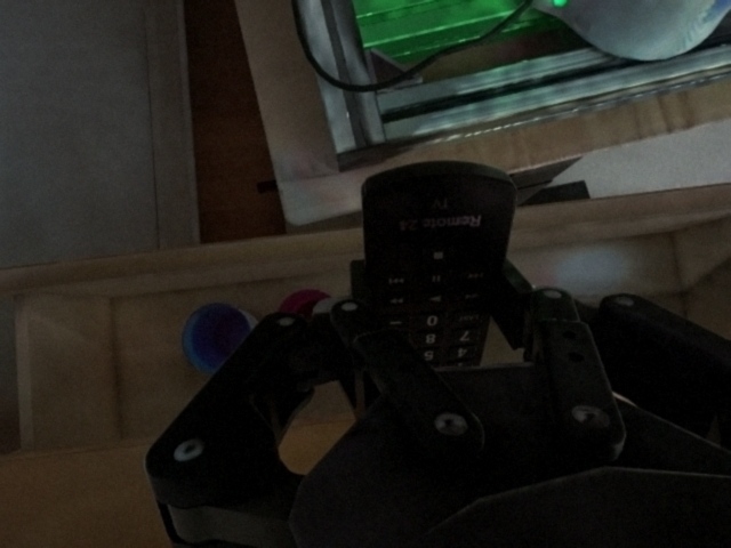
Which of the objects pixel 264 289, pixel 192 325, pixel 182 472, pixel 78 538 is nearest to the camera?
pixel 182 472

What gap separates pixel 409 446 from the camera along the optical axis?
81 millimetres

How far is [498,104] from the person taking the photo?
32.8 cm

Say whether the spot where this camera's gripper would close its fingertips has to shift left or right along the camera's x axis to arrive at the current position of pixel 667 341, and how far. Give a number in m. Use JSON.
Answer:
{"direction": "right", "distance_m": 0.053}

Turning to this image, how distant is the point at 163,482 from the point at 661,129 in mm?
440

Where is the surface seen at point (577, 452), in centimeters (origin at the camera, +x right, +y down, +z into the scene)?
(3.7, 3.1, 7.6)

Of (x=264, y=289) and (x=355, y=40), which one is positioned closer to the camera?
(x=355, y=40)

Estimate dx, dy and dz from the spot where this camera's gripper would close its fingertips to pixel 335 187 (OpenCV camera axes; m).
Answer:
(-0.050, -0.073, 0.186)

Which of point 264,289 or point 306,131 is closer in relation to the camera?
point 306,131

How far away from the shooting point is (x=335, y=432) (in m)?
0.316

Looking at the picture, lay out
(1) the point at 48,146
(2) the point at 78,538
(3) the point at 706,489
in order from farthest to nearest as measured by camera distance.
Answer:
(1) the point at 48,146 > (2) the point at 78,538 > (3) the point at 706,489

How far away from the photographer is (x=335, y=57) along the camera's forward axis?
34.2cm

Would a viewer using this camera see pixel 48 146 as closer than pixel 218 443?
No

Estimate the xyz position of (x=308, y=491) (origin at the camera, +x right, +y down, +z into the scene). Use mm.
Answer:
(-10, 37, 74)

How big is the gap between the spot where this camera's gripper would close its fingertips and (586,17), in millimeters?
267

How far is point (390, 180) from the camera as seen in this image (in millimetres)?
133

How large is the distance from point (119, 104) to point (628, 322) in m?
0.927

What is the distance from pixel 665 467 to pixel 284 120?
35.6 cm

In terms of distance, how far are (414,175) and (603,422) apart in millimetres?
84

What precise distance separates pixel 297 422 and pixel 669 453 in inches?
11.04

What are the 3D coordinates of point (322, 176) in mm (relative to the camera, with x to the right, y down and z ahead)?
(-36, -82, 364)

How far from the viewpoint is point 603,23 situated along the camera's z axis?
1.013 ft

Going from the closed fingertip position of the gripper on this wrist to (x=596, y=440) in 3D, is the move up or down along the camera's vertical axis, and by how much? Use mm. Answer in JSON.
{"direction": "down", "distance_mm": 28}

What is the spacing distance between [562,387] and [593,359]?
1.4 centimetres

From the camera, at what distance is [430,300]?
15.8cm

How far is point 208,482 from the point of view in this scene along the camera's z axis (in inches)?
3.03

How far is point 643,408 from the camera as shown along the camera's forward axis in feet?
0.394
